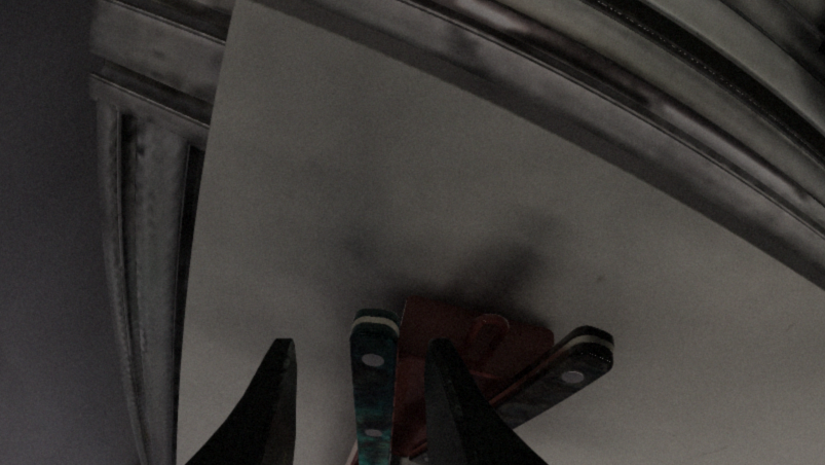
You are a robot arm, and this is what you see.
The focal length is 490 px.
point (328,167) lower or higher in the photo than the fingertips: Higher.
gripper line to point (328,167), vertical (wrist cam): Up by 1.9 inches.
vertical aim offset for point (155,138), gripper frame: Up by 2.1 inches.
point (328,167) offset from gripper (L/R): Left by 0.4 inches.
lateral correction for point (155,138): Left by 2.8 inches.
